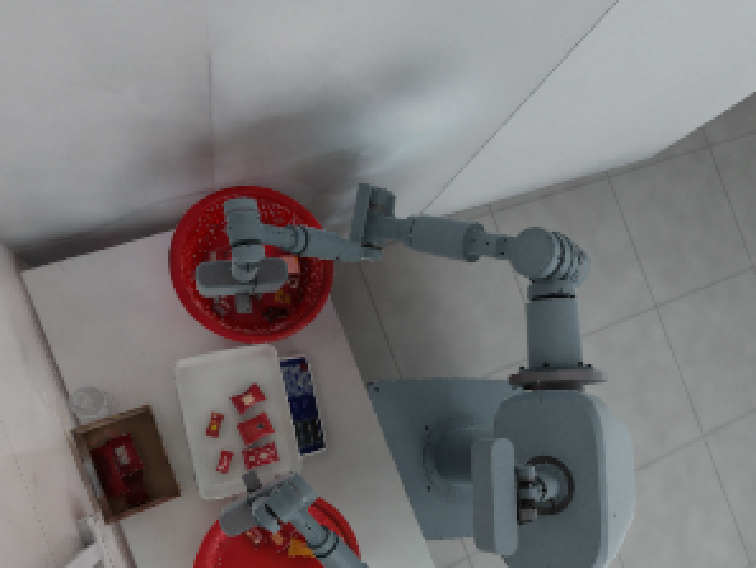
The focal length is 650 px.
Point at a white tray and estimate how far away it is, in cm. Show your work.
Location: (258, 362)
Endpoints: (185, 431), (289, 408)
Apparent span = sqrt((289 - 185)^2 + (431 - 408)^2) = 107 px
Actual span: about 21.7 cm
Depth = focal length * actual span / apparent span = 650 * 21.7 / 107 = 131.8 cm
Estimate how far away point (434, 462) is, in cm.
201.2
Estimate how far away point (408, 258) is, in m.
2.456
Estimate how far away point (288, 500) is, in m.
1.030
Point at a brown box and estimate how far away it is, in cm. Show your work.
Location: (154, 462)
Endpoints: (109, 415), (144, 511)
Apparent span = sqrt((144 - 109)^2 + (511 - 415)^2) = 102 px
Actual span: about 21.5 cm
Depth = focal length * actual span / apparent span = 650 * 21.5 / 102 = 137.0 cm
